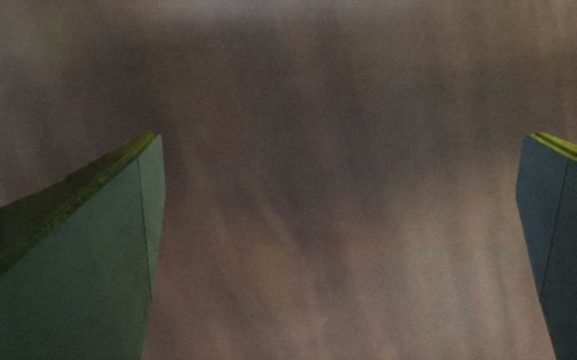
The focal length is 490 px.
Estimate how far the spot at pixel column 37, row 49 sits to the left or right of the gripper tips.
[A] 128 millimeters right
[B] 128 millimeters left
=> B
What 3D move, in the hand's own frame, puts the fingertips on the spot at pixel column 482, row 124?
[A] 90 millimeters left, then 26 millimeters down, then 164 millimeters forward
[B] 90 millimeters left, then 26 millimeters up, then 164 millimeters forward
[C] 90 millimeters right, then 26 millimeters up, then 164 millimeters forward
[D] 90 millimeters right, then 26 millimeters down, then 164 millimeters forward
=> D
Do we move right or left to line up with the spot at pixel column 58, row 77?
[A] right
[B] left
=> B
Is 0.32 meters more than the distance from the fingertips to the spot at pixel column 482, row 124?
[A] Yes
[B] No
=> A
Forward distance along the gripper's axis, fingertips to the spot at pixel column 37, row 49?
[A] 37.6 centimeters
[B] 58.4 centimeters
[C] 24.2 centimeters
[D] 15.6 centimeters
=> D
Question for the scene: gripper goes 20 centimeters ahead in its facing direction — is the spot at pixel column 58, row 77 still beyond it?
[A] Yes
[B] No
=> B
